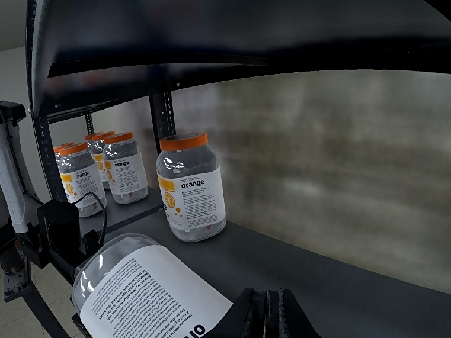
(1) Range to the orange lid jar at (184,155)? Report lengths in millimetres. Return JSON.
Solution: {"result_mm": 494}
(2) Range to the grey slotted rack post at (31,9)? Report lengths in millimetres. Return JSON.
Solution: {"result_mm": 315}
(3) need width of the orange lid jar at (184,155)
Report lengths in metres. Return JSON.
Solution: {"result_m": 0.14}
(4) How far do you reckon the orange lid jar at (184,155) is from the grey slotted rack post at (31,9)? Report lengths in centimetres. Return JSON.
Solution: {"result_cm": 55}
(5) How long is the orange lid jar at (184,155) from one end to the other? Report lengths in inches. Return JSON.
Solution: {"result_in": 10}
